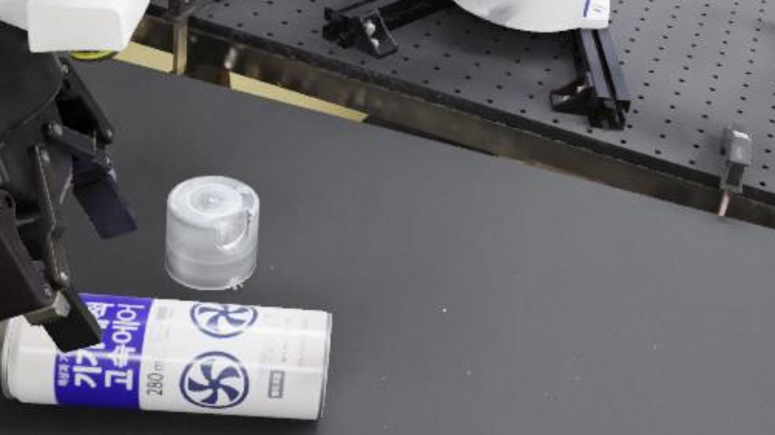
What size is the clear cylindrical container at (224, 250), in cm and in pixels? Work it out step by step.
Actual size ~ 7.6 cm
Opposite edges: (210, 289), (214, 175)
Size in pixels = sqrt((214 - 210)**2 + (289 - 175)**2) = 114 px
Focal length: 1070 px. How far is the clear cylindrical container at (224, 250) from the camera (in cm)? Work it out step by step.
Depth = focal length * actual size / size in pixels = 1070 * 7.6 / 114 = 71.3 cm
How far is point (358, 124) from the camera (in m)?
0.902
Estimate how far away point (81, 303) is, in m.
0.517
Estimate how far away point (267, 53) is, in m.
0.961
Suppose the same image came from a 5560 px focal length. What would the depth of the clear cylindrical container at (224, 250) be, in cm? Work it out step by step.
Depth = focal length * actual size / size in pixels = 5560 * 7.6 / 114 = 370.7 cm
